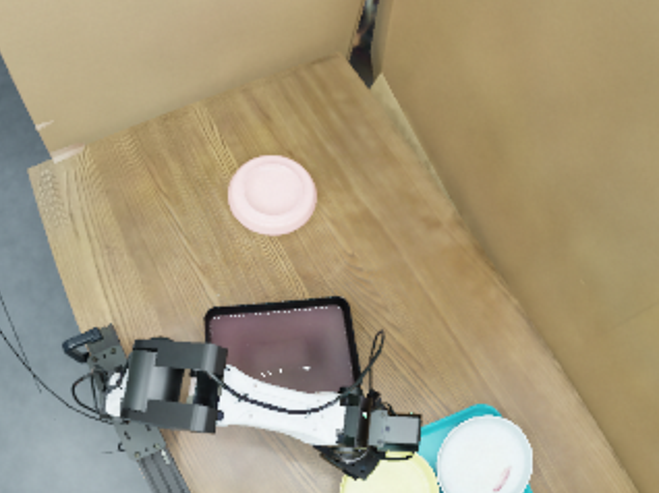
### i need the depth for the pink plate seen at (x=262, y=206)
about 109.6 centimetres

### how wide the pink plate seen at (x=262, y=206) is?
about 17.8 centimetres

